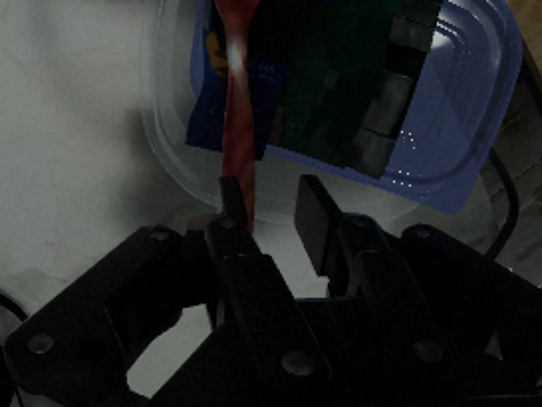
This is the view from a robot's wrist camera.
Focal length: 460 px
* **depth of the spot at (227, 267):** 9.8 centimetres
* **far object the spot at (274, 271) vs the green packet near (336, 86):** the green packet near (336, 86)
* **est. distance the spot at (8, 195) to the spot at (34, 241):** 3.8 centimetres
